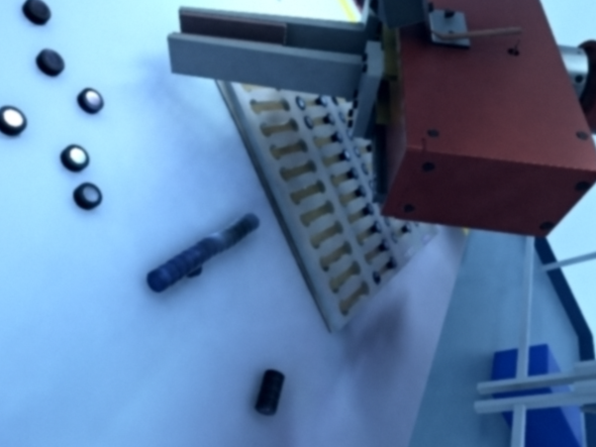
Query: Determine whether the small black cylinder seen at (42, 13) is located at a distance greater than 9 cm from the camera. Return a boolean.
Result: true
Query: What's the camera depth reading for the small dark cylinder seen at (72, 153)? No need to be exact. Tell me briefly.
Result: 20 cm from the camera.
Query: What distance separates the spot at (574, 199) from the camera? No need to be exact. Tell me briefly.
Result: Approximately 20 cm.
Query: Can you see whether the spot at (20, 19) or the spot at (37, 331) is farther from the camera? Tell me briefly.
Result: The spot at (20, 19).
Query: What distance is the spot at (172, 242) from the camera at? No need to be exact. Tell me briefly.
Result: 23 cm from the camera.
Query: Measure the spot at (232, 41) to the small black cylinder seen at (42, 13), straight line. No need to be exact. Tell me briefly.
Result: Around 8 cm.
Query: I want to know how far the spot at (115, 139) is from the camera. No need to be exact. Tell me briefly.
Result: Somewhere near 22 cm.
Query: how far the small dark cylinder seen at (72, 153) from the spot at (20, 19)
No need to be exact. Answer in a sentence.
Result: That's roughly 6 cm.
